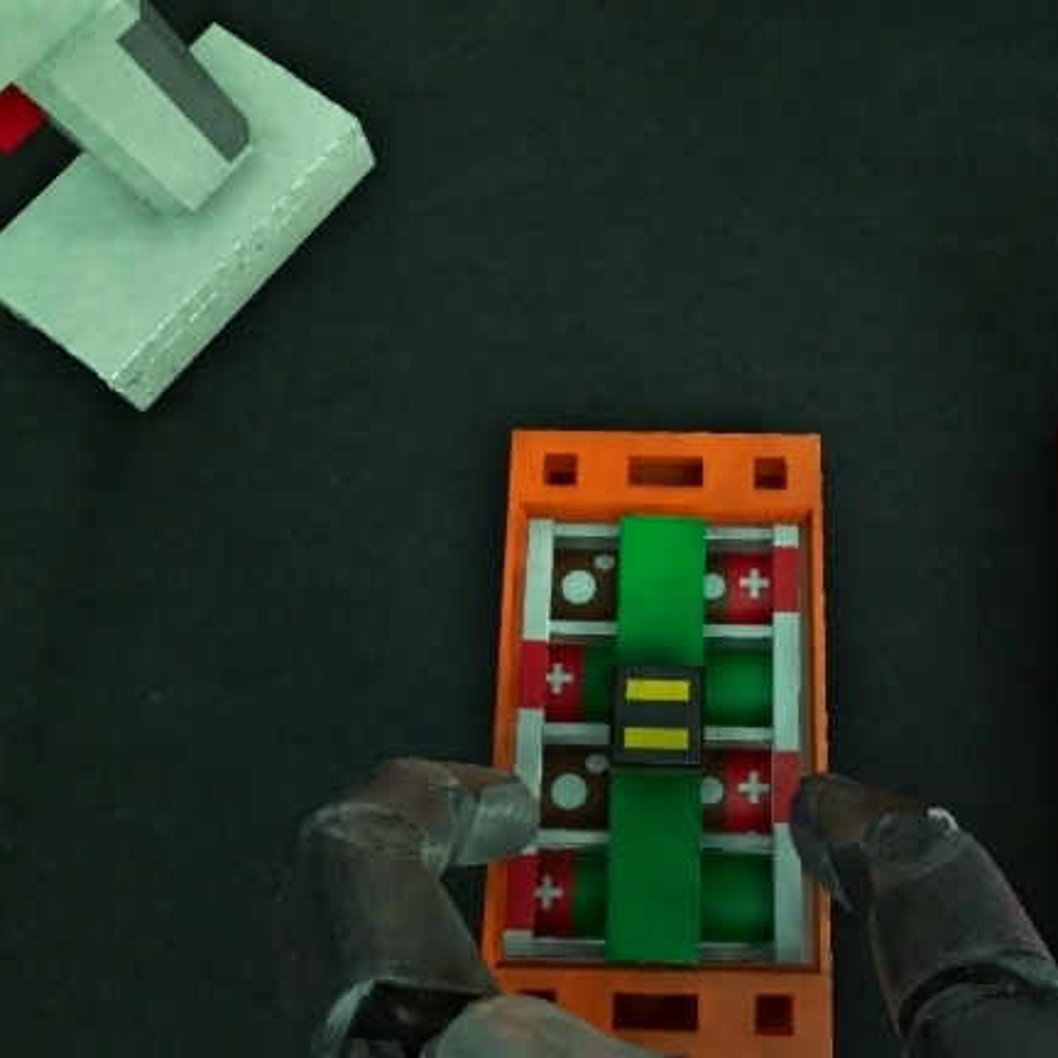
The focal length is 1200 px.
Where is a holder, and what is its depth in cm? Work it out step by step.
Pixel: (664, 655)
Opposite edges: (651, 962), (659, 517)
Size in pixels = sqrt((659 - 651)^2 + (962 - 517)^2) = 445 px
Actual size ≈ 9.9 cm
Distance from the camera = focal length * actual size / size in pixels = 1200 * 9.9 / 445 = 26.7 cm
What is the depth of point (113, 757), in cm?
30.2
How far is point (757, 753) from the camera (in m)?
0.280
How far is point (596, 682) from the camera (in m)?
0.281
